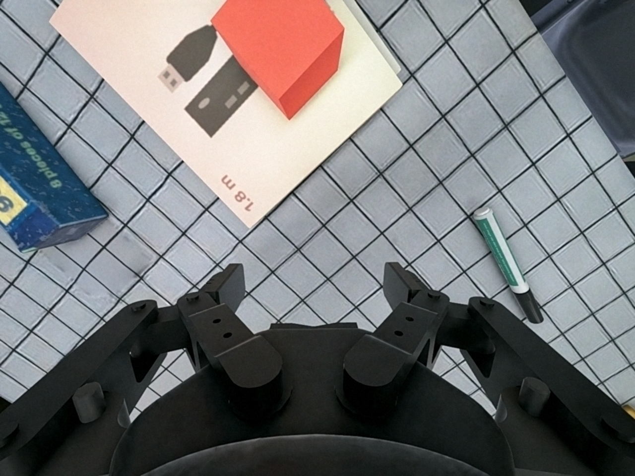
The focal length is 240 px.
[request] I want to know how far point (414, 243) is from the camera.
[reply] I'd estimate 9.9 inches.
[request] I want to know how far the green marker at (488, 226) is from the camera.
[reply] I'd estimate 9.1 inches.
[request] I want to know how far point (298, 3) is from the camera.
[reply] I'd estimate 4.7 inches.
